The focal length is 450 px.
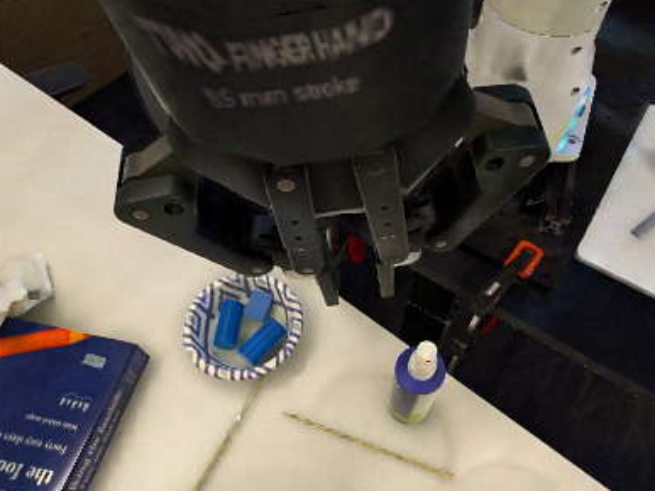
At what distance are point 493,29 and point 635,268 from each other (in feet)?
0.944

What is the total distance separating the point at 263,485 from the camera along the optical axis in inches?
19.78

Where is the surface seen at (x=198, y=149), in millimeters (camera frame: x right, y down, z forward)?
(-33, -24, 128)

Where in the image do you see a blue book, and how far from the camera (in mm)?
(39, 437), 511 mm

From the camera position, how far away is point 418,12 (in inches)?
3.03

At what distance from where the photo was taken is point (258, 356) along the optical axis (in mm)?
568

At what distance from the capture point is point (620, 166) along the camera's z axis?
1.779 ft

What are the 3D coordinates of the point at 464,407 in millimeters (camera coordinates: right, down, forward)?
(174, 206, 535)

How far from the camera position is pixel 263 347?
1.876 feet

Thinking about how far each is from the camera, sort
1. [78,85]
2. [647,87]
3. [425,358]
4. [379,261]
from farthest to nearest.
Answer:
[78,85] > [647,87] > [425,358] > [379,261]

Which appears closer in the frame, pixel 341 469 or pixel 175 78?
pixel 175 78

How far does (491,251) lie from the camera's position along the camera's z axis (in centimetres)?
47.9

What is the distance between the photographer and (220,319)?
0.597 meters

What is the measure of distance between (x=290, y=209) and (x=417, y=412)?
0.405 metres

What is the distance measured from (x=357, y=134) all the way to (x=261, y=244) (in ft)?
0.310

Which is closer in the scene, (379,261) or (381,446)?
(379,261)

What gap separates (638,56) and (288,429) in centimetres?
72.7

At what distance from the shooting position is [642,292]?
448 mm
